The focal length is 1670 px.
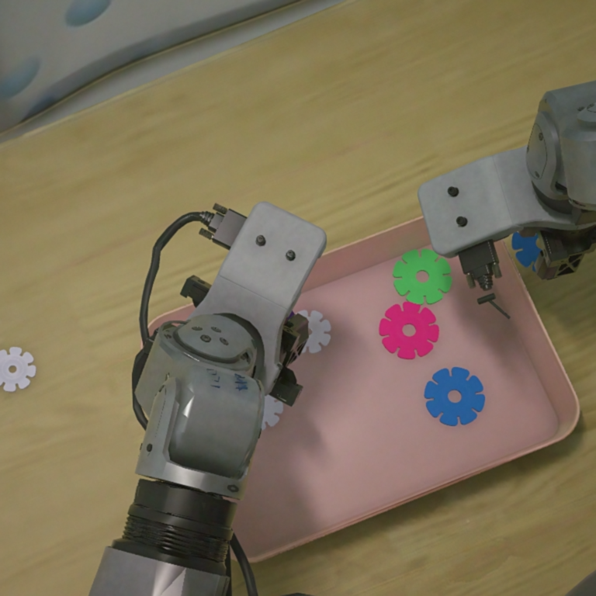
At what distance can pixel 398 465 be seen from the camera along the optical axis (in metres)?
1.134

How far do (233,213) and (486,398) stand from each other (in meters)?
0.253

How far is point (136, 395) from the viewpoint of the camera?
938 millimetres

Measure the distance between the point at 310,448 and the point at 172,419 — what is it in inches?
10.86

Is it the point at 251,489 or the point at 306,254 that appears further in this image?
the point at 251,489

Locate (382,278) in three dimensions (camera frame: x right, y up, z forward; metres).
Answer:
(0.060, 0.014, 1.178)

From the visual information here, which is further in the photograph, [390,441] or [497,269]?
[390,441]

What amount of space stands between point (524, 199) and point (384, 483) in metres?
0.234

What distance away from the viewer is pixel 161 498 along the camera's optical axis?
34.17 inches

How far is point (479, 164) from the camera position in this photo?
101.8 cm

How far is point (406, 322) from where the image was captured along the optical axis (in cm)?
116.5

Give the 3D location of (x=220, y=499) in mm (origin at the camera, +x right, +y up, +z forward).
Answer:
(-41, -106, 874)

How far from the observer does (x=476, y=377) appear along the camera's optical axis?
115.3 cm

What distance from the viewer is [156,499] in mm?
869

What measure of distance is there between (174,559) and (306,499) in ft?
0.905

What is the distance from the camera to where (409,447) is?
3.734 feet
